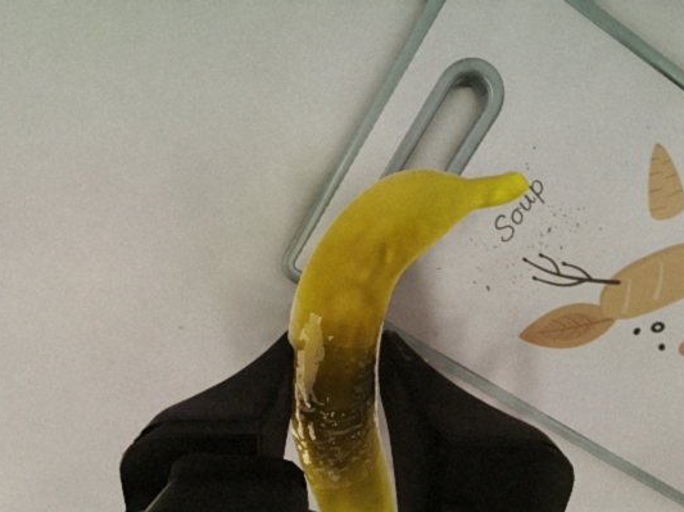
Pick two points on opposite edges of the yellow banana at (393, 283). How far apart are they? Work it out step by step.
Real span ≈ 12.4 cm
Edges: (309, 487), (440, 170)
Span in pixels = √((440 - 309)² + (487 - 170)²) = 343 px
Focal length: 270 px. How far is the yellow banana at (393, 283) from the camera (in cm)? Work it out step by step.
Distance from the camera = focal length × real span / span in pixels = 270 × 12.4 / 343 = 9.8 cm
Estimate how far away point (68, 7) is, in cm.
15.7
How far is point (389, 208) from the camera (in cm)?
8.8
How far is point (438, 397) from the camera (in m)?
0.067
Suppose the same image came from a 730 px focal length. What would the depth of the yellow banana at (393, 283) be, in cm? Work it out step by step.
Distance from the camera = focal length × real span / span in pixels = 730 × 12.4 / 343 = 26.4 cm
